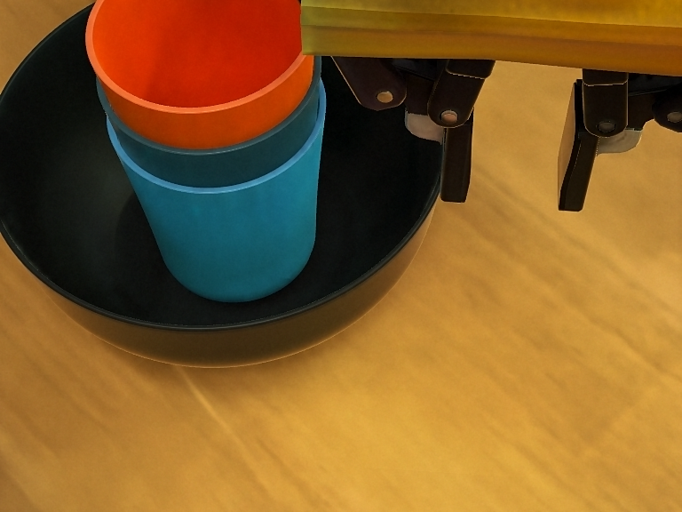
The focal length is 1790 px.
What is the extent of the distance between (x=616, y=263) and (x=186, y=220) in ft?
0.56

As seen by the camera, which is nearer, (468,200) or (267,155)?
(267,155)

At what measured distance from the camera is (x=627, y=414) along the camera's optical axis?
649 mm

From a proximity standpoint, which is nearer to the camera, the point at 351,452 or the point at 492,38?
the point at 492,38

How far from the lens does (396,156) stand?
2.286 feet

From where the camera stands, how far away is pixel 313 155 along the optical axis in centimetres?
62.6

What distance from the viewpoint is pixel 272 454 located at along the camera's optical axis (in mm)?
647

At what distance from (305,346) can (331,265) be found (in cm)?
6.6

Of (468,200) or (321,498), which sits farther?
(468,200)

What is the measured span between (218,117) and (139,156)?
0.04m

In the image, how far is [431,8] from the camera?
339 millimetres

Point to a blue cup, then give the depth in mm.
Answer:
(232, 264), 652 mm

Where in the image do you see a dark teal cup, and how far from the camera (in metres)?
(213, 165), 0.598 metres

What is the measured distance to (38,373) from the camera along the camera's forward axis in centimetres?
67.3

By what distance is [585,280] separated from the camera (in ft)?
2.25

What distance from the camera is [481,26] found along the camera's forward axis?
1.118 ft

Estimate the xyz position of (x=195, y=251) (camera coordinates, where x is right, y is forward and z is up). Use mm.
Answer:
(-52, 647, 2)

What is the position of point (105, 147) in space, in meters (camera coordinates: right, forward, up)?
(-0.094, 0.715, 0.043)
